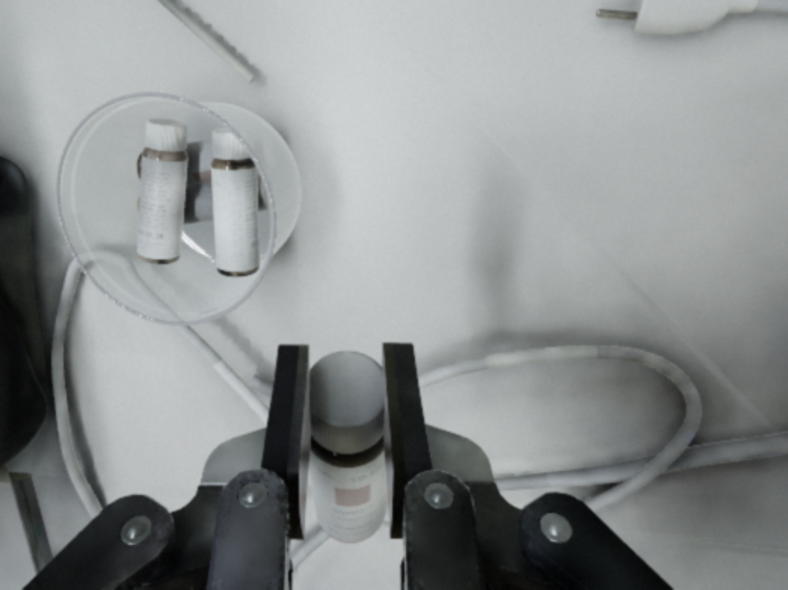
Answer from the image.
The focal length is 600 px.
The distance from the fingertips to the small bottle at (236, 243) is 18.0 cm.
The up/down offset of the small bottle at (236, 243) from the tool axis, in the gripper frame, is 5.9 cm down.
